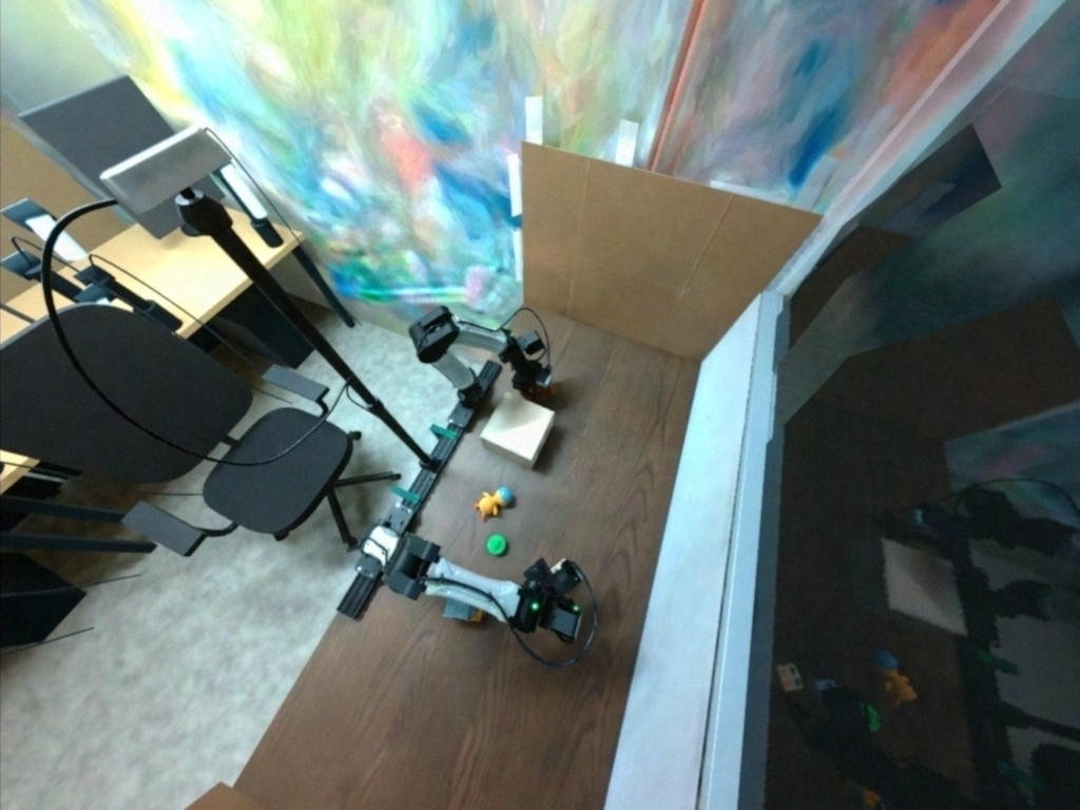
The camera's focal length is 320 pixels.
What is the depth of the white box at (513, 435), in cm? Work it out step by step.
Real size ≈ 20.3 cm
Endpoints: (504, 457), (529, 401)
Size in pixels = √((529 - 504)² + (457 - 401)²) = 61 px
Distance = focal length × real size / size in pixels = 320 × 20.3 / 61 = 106.5 cm
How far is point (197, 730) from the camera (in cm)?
128.9
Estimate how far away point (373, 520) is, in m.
1.673
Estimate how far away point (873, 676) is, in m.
0.355
